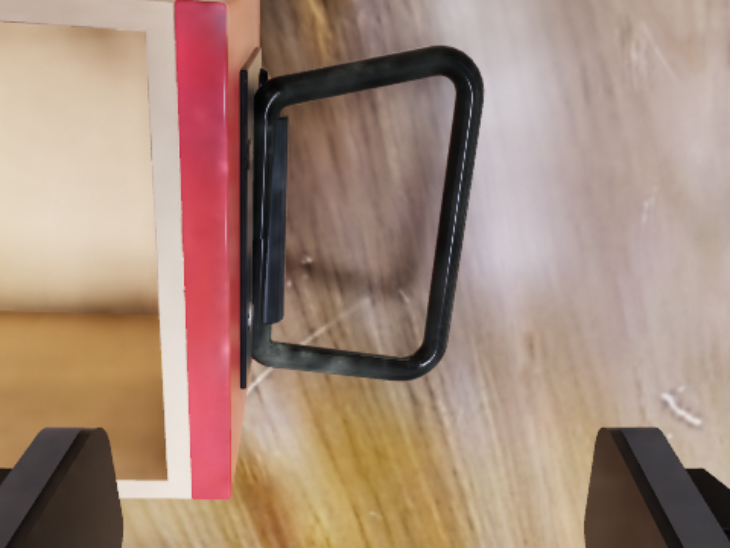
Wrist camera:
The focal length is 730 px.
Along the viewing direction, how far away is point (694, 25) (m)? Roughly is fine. around 0.22 meters
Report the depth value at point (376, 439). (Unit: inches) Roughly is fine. around 11 inches
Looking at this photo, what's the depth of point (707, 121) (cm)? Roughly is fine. around 23 centimeters
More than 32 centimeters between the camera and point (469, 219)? no
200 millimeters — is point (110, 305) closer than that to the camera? no
